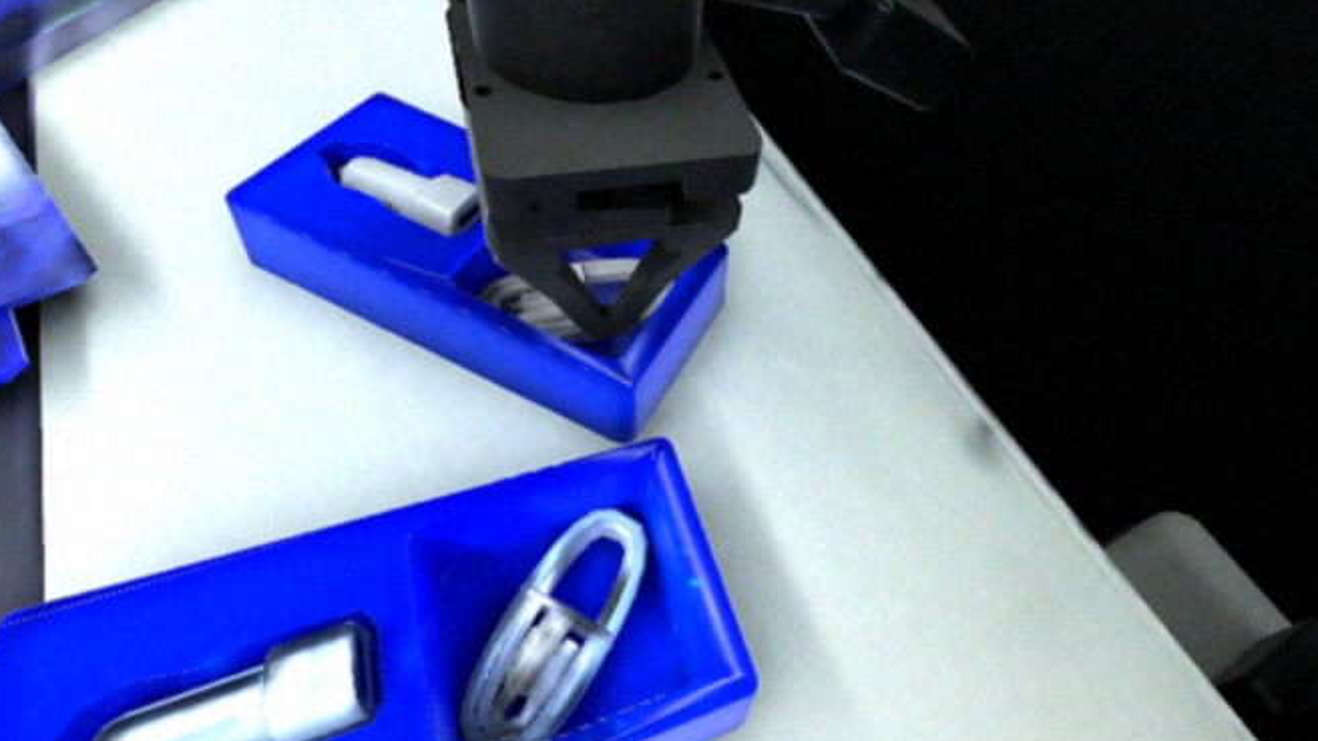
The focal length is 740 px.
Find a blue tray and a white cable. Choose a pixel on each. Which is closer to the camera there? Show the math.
Blue tray: pixel (412, 290), depth ≈ 24.5 cm
White cable: pixel (541, 681), depth ≈ 19.5 cm
Depths: 19.5 < 24.5
Answer: white cable
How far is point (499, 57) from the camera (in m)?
0.17
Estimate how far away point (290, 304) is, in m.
0.27
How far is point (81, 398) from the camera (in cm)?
23.5
